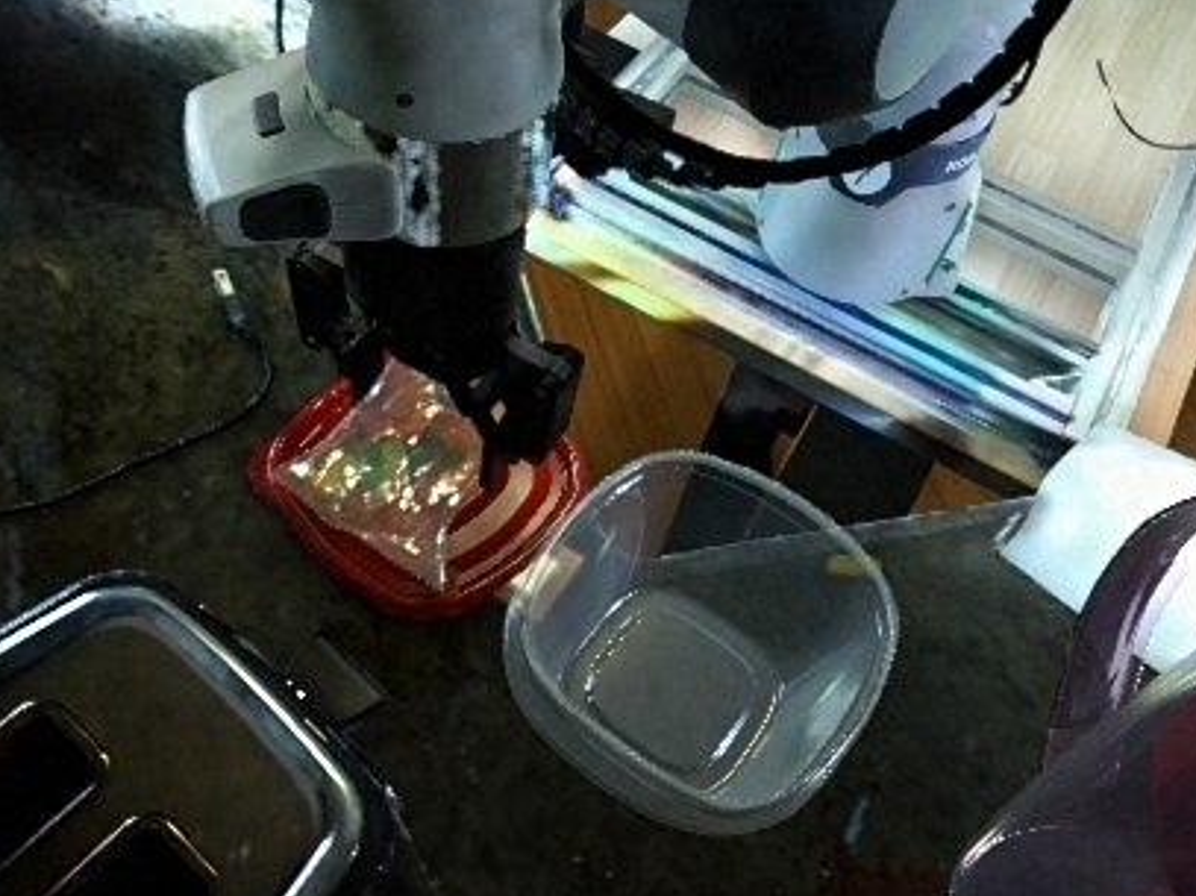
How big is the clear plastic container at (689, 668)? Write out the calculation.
Real span ≈ 15.6 cm
Edge pixels: (551, 534), (848, 747)
Span in the image = sqrt((848 - 551)^2 + (747 - 534)^2) = 365 px
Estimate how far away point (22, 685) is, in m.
0.308
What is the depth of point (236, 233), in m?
0.349
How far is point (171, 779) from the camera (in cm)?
29.8
